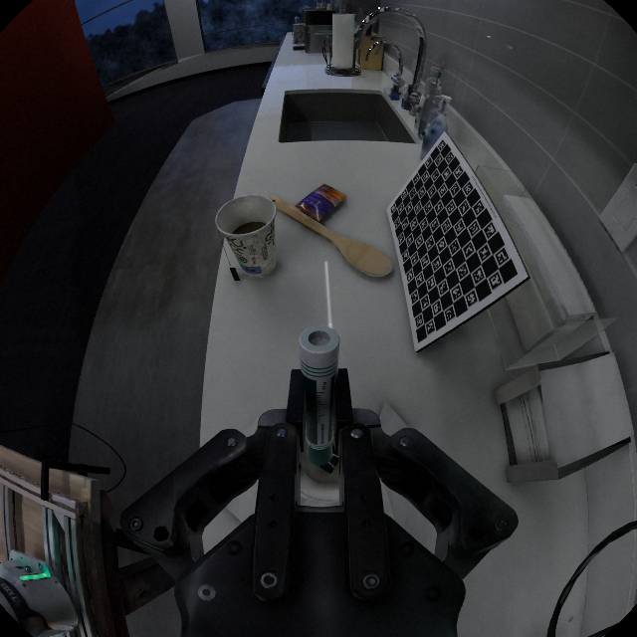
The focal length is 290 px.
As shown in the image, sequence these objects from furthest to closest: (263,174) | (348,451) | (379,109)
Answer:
1. (379,109)
2. (263,174)
3. (348,451)

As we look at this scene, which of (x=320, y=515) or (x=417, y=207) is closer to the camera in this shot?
(x=320, y=515)

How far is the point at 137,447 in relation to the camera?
1.094 metres

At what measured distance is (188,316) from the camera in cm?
142.6

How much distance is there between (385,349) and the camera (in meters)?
0.414

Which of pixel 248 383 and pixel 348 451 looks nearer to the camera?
pixel 348 451

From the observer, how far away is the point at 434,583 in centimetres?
5.4

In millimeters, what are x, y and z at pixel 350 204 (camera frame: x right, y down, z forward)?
(66, -231, 566)

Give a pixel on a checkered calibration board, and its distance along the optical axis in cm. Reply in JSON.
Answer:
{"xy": [437, 237], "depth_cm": 39.4}

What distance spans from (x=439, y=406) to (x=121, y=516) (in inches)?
15.23

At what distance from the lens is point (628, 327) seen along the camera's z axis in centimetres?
25.5

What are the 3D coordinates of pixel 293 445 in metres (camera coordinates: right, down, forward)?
(-0.009, 0.046, 0.100)

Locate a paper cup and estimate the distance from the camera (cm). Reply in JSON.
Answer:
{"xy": [236, 223], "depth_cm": 44.0}

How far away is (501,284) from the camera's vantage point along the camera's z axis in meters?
0.277

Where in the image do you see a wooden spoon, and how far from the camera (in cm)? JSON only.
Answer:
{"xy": [382, 264], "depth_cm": 47.8}

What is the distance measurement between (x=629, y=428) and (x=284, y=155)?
88.2 centimetres

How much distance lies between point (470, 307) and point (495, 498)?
28.3 centimetres

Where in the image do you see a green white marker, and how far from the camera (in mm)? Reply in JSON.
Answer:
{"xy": [315, 371], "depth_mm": 123}

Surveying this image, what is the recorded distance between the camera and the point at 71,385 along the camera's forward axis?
1220mm

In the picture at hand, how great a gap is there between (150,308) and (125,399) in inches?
20.60

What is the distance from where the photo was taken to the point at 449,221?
1.217 ft
